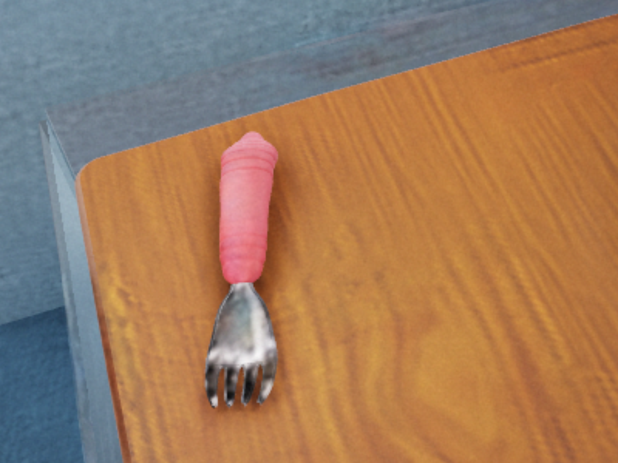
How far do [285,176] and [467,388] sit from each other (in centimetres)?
12.8

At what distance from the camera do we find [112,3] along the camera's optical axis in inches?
18.72

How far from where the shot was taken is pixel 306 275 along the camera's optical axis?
1.233 feet

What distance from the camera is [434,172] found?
402 millimetres

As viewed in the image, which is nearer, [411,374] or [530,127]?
[411,374]

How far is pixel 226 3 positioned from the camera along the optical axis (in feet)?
1.617

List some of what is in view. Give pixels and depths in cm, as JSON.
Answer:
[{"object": "pink handled fork", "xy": [240, 219], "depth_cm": 37.5}]

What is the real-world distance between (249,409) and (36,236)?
0.279m

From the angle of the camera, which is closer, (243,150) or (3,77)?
(243,150)

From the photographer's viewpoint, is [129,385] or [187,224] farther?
[187,224]

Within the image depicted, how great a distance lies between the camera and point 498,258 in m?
0.371

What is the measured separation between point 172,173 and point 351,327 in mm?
116

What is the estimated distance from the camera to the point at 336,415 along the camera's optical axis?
1.107ft

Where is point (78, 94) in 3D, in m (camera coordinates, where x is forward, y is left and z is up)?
(0.507, 0.126, 0.075)

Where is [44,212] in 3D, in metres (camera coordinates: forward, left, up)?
(0.560, 0.157, 0.012)

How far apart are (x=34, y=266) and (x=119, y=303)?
234 mm

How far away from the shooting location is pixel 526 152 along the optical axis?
0.404 metres

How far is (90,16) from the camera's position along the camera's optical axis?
0.477 metres
